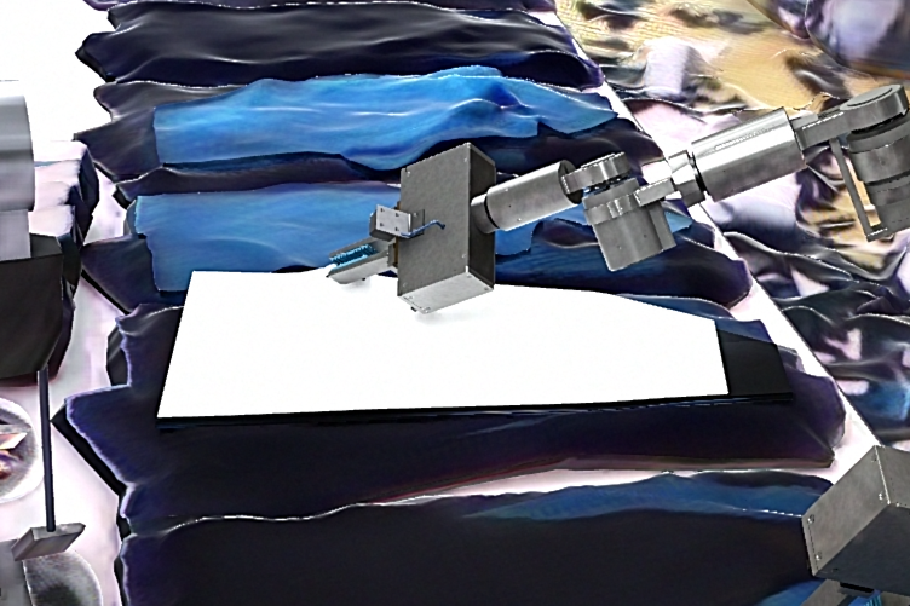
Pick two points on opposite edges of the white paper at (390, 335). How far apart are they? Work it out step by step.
Actual size: about 51.8 cm
Opposite edges: (176, 343), (713, 324)
Size in the image = sqrt((713 - 176)^2 + (343 - 324)^2) = 537 px
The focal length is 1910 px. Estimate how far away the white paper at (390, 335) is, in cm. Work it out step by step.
Depth = focal length * actual size / size in the image = 1910 * 51.8 / 537 = 184.2 cm
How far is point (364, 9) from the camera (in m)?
2.78
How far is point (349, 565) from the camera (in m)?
1.52
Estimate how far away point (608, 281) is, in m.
2.04
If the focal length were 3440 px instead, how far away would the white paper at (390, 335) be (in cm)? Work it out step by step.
Depth = focal length * actual size / size in the image = 3440 * 51.8 / 537 = 331.8 cm
